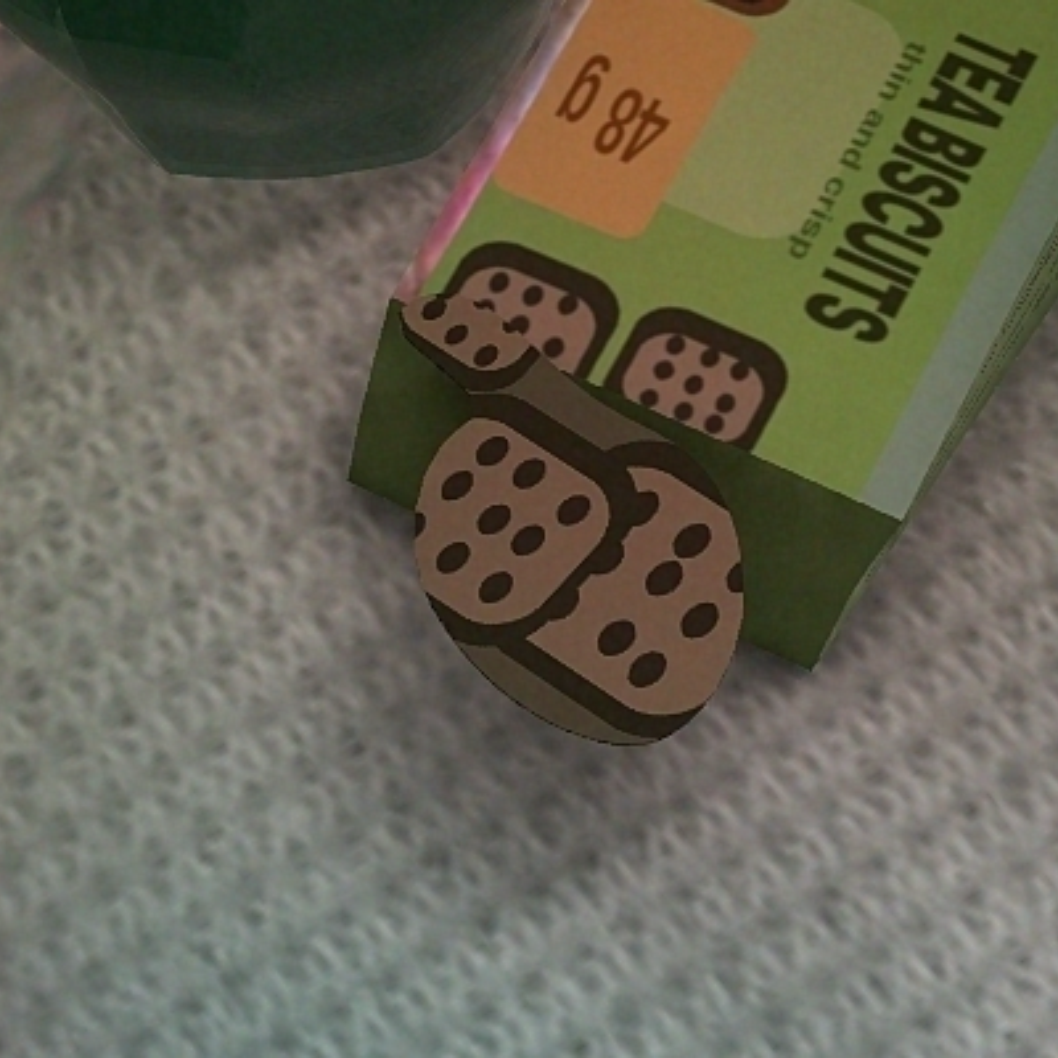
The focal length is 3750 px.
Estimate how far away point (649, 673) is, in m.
0.460
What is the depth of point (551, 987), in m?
0.486
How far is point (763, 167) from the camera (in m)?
0.503
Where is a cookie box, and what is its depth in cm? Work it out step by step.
Location: (625, 506)
Edge pixels: (497, 117), (967, 431)
Span in pixels = √((967 − 497)² + (431 − 117)²) = 565 px
Actual span ≈ 7.6 cm
Distance = focal length × actual span / span in pixels = 3750 × 7.6 / 565 = 50.4 cm
